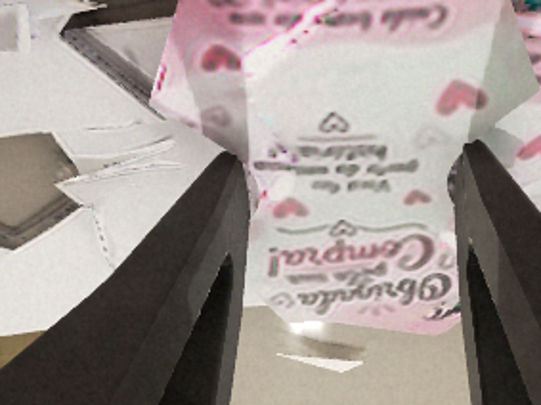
Between the spot at (25, 398) and the pink tag at (335, 226), the more distant from the lens is the pink tag at (335, 226).
Seen from the camera, the spot at (213, 220) lies at a depth of 8.4 cm.
From where the picture was taken, the spot at (524, 144) is about 10.2 cm away.
Seen from the camera, the spot at (310, 279) lies further off than the spot at (178, 42) by about 4.0 cm.
